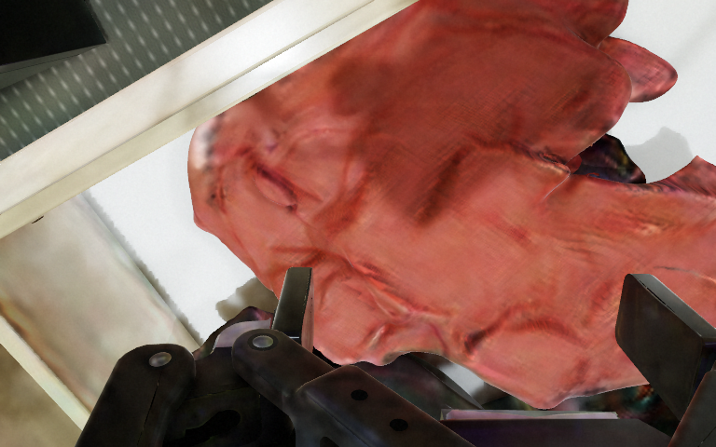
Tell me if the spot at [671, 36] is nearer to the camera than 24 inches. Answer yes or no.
yes
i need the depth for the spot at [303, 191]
15.7 inches
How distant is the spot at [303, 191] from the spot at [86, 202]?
7.0 inches
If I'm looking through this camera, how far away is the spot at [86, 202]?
17.3 inches
